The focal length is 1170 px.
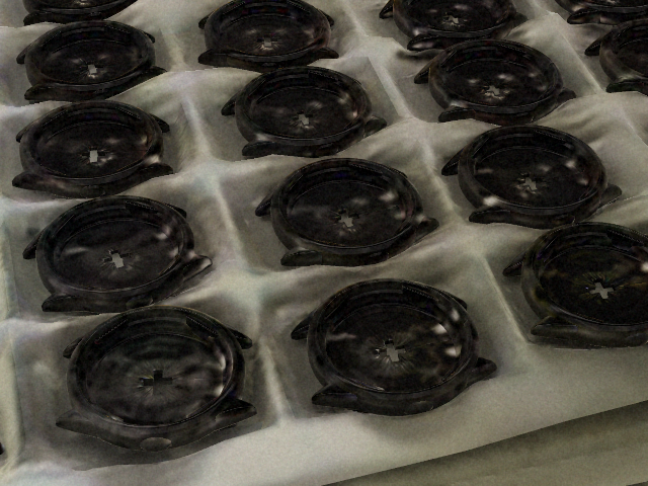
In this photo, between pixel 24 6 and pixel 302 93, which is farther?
pixel 24 6

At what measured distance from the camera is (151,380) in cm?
31.0

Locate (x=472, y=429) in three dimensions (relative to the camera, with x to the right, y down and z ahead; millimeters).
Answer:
(37, 47, 294)

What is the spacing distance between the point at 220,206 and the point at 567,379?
119 millimetres

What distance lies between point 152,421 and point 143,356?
0.075 ft

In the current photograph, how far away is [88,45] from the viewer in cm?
43.4

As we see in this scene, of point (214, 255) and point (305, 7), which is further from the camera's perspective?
point (305, 7)

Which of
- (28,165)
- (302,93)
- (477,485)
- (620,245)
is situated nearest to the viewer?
(477,485)

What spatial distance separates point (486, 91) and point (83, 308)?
0.535 ft

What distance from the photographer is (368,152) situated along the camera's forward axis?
0.378 metres

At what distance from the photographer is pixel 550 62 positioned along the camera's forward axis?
1.344 ft

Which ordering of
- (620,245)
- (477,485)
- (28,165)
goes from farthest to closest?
(28,165) > (620,245) > (477,485)

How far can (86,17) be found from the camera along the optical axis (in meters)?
0.441

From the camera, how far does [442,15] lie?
445 mm

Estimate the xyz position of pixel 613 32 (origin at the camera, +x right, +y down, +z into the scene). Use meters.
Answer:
(0.105, -0.076, 0.422)

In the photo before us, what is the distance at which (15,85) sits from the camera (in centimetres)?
42.0

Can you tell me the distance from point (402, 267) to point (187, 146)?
0.088m

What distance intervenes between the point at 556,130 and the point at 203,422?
160mm

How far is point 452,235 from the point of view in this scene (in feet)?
1.127

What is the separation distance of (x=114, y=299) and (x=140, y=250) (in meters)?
0.027

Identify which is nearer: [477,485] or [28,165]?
[477,485]

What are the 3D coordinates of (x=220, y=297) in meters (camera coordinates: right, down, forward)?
(-0.029, 0.015, 0.328)

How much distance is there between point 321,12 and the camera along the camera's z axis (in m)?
0.436
